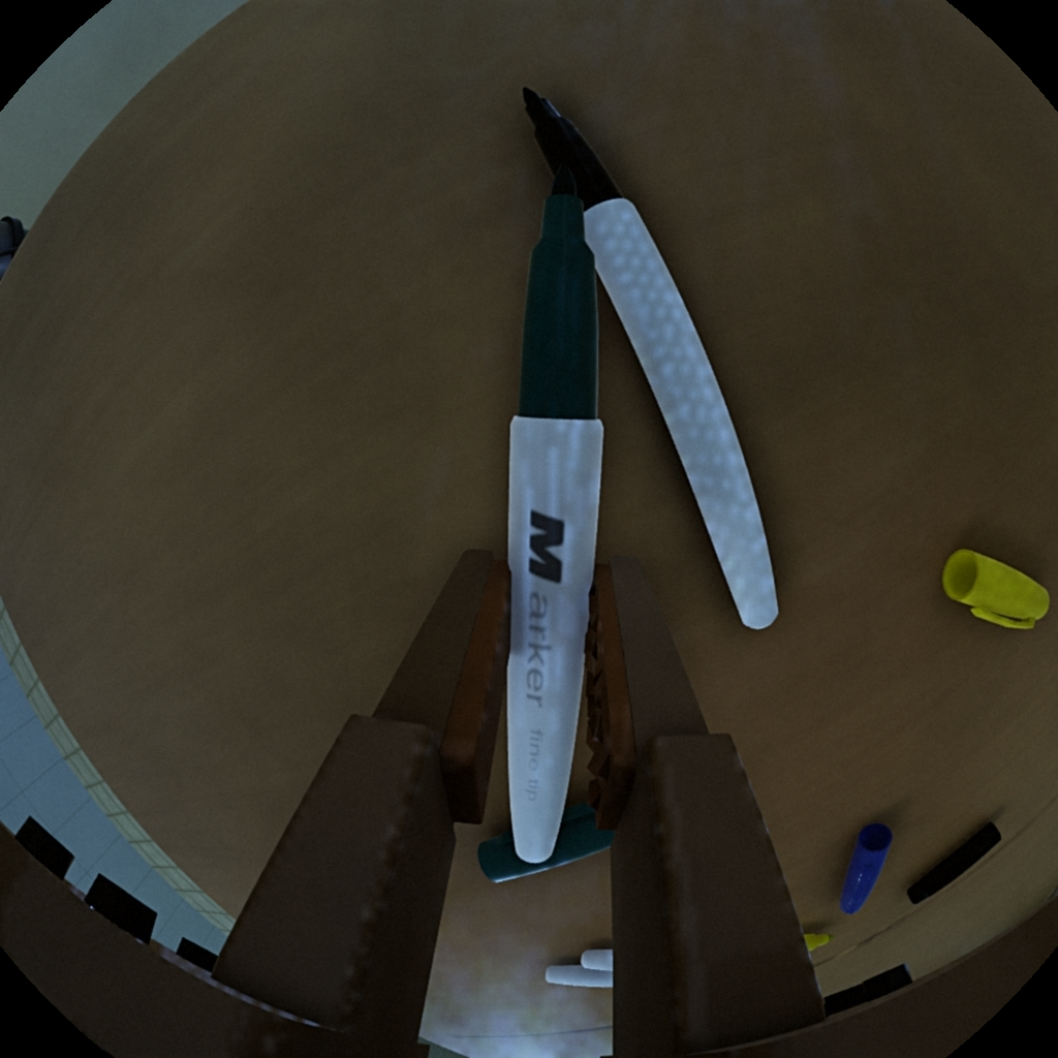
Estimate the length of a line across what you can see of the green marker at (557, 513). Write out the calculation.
Actual size ≈ 1.2 cm
Edge pixels: (509, 512), (598, 515)
Apparent size = √((598 − 509)² + (515 − 512)²) = 89 px
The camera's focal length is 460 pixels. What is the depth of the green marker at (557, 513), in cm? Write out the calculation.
Depth = focal length × actual size / apparent size = 460 × 1.2 / 89 = 6.2 cm
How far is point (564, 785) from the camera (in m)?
0.073
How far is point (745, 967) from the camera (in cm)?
1.5
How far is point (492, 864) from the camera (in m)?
0.101
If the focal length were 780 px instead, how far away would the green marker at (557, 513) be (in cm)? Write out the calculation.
Depth = focal length × actual size / apparent size = 780 × 1.2 / 89 = 10.5 cm
